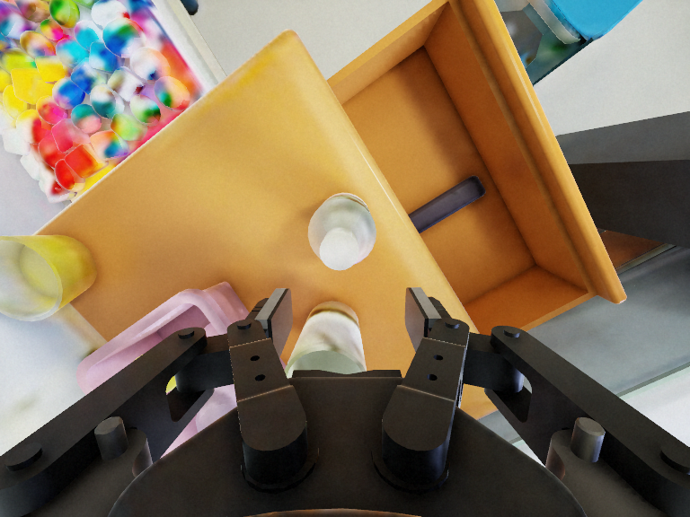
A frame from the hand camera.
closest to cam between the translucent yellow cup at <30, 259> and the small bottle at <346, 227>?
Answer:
The small bottle
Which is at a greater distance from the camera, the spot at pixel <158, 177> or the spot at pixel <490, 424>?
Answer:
The spot at pixel <490, 424>
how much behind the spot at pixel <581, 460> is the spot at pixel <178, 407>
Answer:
33 mm
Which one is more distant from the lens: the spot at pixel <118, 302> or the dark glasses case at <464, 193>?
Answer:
The dark glasses case at <464, 193>
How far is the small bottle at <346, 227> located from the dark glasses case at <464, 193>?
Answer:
349 mm
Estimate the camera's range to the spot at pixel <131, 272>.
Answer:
360 mm
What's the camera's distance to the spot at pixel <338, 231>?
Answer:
193 mm
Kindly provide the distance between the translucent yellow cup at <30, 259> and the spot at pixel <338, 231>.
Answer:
381 mm
